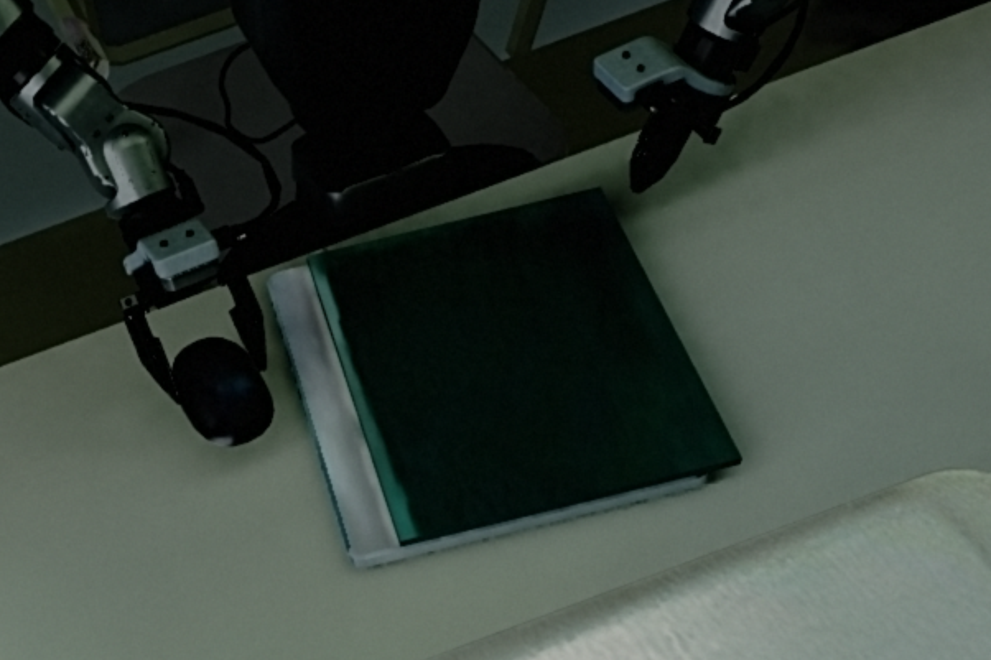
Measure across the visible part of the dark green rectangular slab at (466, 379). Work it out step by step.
Physical span ~ 29.0 cm
Endpoints: (306, 419), (674, 329)
Span in the image = sqrt((674 - 306)**2 + (419 - 329)**2) = 379 px
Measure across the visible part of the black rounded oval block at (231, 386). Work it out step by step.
Physical span ~ 6.5 cm
Endpoints: (182, 411), (259, 372)
Span in the image = sqrt((259 - 182)**2 + (411 - 372)**2) = 86 px
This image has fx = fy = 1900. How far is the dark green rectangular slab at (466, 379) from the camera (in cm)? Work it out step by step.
Distance from the camera = focal length * physical span / span in the image = 1900 * 29.0 / 379 = 145.4 cm
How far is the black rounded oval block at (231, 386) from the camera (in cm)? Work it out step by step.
Distance from the camera = focal length * physical span / span in the image = 1900 * 6.5 / 86 = 143.6 cm
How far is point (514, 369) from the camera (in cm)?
144.4
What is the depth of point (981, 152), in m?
1.579
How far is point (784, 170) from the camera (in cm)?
159.6
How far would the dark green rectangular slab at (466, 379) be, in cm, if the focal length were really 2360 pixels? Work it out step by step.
Distance from the camera = focal length * physical span / span in the image = 2360 * 29.0 / 379 = 180.6 cm
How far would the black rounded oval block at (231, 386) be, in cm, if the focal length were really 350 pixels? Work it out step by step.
Distance from the camera = focal length * physical span / span in the image = 350 * 6.5 / 86 = 26.5 cm
